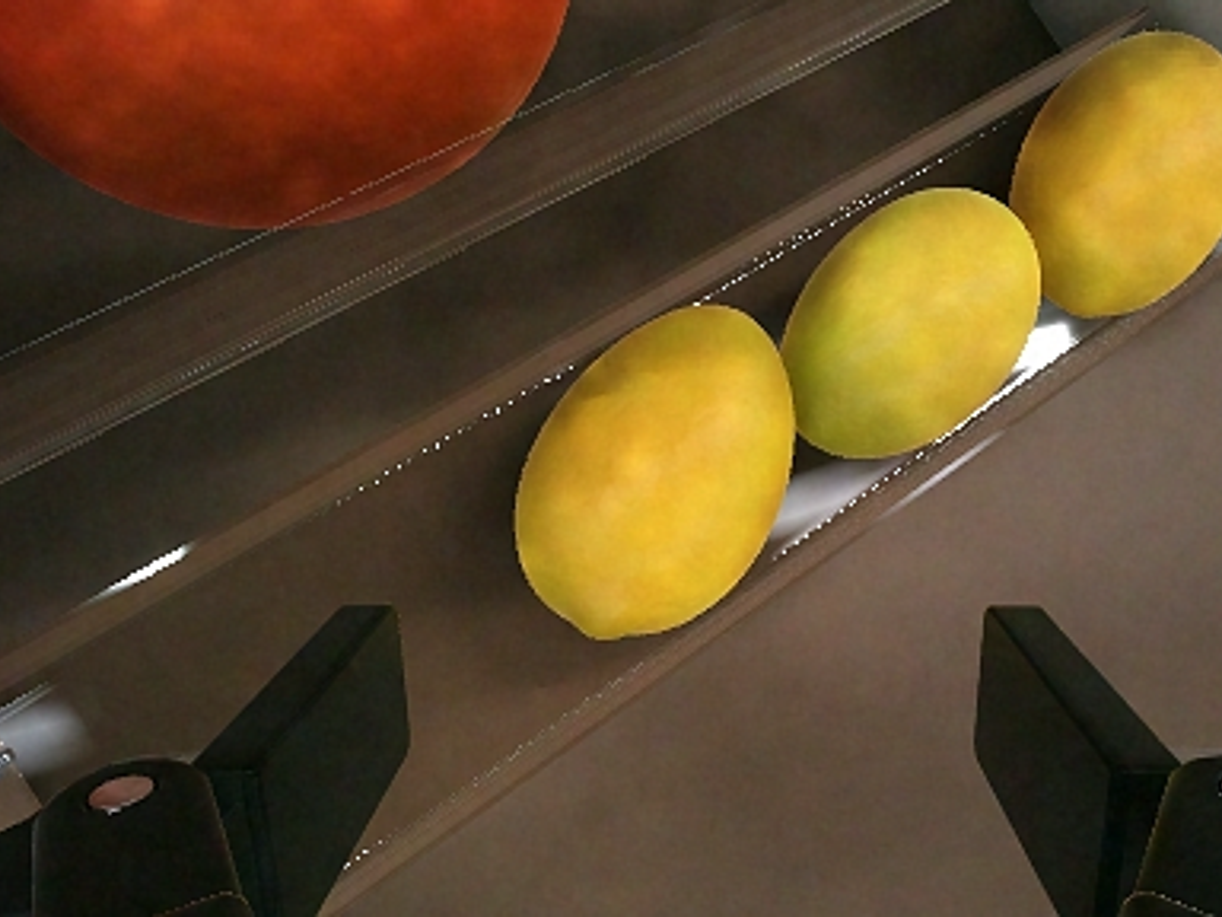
I need the width of the yellow lemon near 663,523. [mm] Just the number.
=> 53
Longest visible extent of the yellow lemon near 663,523, in mm? Just the number.
=> 74
the depth at the yellow lemon near 663,523, in mm? Just the number.
=> 174
